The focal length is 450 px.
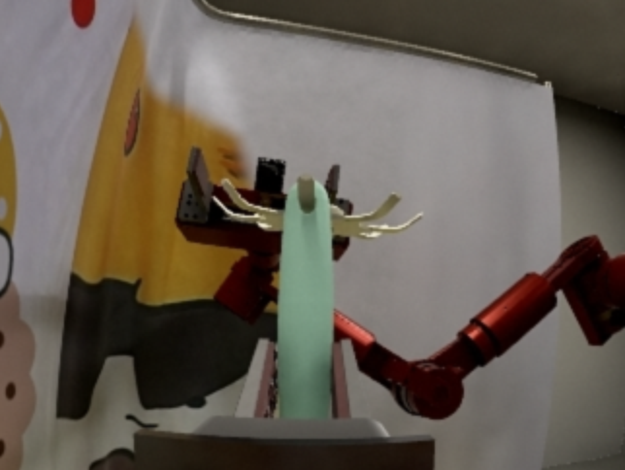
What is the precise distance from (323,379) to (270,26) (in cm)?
75.5

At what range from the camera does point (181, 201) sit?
39.7cm

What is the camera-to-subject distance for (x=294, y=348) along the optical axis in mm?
154

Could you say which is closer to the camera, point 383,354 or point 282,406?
point 282,406

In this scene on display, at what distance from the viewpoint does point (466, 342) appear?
561mm

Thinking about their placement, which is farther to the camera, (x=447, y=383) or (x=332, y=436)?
(x=447, y=383)

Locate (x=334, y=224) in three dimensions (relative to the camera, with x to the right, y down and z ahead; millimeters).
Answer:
(10, -5, 210)

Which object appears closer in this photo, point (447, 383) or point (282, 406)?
point (282, 406)

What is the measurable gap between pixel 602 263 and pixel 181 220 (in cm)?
57.0

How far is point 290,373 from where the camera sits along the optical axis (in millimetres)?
151

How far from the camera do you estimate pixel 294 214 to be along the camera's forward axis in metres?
0.177

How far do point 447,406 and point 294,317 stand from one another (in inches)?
15.85

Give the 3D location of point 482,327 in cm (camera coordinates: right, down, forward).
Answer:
(22.1, 12.2, 55.9)

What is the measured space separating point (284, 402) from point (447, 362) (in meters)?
0.459

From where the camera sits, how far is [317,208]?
7.00 inches

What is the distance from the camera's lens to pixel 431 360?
0.553 m

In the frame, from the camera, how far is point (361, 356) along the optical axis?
56.9 cm

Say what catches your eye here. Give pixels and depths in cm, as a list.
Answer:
- white utensil rack (336, 220): 20.0 cm
- ladle (309, 317): 15.9 cm
